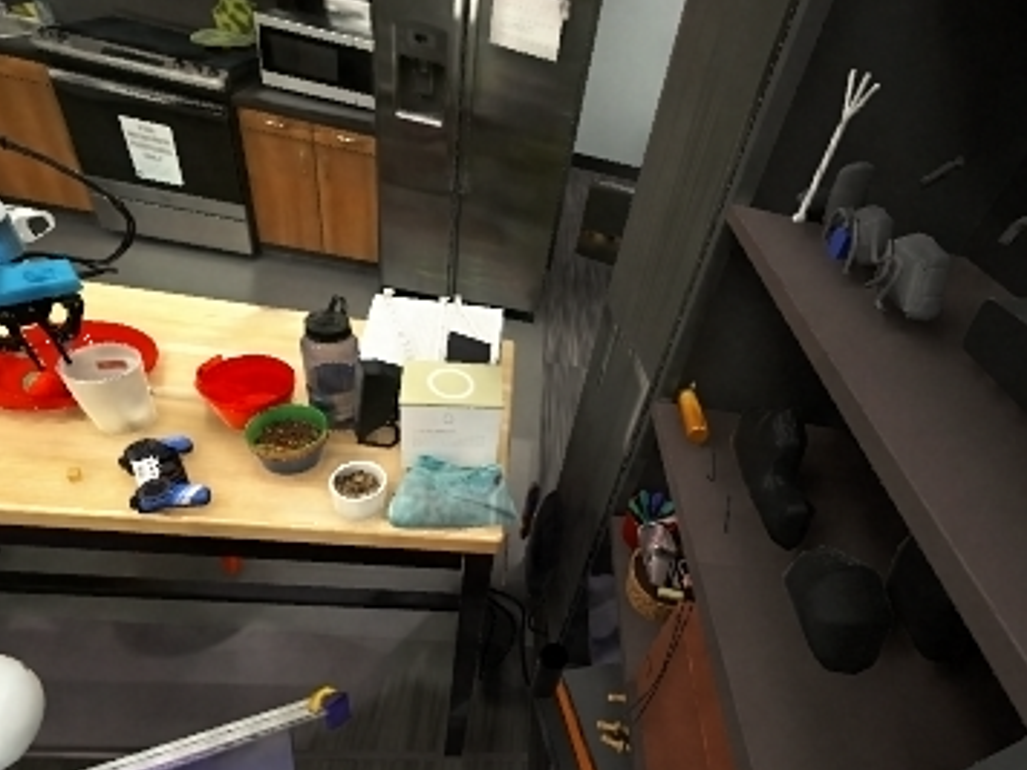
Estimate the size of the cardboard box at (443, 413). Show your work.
True span ≈ 16.1 cm
Edge pixels: (400, 413), (501, 413)
Span in the image = 501 - 400 = 101 px
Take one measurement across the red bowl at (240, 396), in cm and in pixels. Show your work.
True span ≈ 14.8 cm
Edge pixels: (210, 405), (281, 360)
Span in the image = sqrt((281 - 210)^2 + (405 - 360)^2) = 84 px
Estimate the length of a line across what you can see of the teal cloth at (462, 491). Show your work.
True span ≈ 18.5 cm
Edge pixels: (395, 491), (509, 491)
Span in the image = 509 - 395 = 114 px
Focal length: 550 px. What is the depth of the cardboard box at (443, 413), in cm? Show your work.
Depth = focal length * true span / span in the image = 550 * 16.1 / 101 = 87.7 cm
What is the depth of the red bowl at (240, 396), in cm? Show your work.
Depth = focal length * true span / span in the image = 550 * 14.8 / 84 = 96.9 cm
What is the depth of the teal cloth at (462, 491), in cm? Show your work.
Depth = focal length * true span / span in the image = 550 * 18.5 / 114 = 89.3 cm
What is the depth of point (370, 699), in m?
1.62
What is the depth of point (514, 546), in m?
2.14
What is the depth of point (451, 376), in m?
0.95
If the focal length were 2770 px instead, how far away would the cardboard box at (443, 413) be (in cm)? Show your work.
Depth = focal length * true span / span in the image = 2770 * 16.1 / 101 = 441.6 cm
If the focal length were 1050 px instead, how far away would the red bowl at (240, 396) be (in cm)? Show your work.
Depth = focal length * true span / span in the image = 1050 * 14.8 / 84 = 185.0 cm
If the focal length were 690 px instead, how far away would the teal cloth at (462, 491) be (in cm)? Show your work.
Depth = focal length * true span / span in the image = 690 * 18.5 / 114 = 112.0 cm
